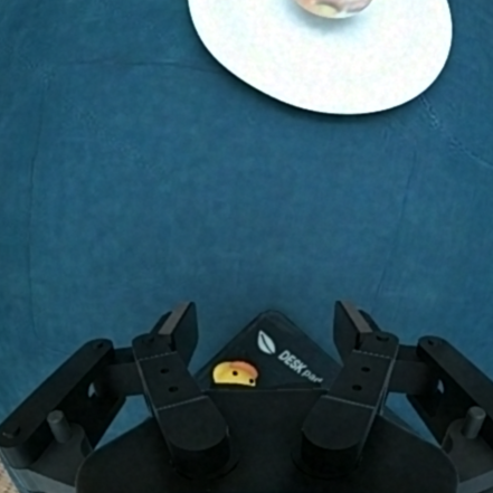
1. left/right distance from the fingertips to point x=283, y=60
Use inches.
From here, 0.5 in to the right.
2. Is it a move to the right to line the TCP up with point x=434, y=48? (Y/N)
Y
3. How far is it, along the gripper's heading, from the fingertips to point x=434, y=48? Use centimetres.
Around 8.1 cm to go.
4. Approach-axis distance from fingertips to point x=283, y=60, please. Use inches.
3.6 in.
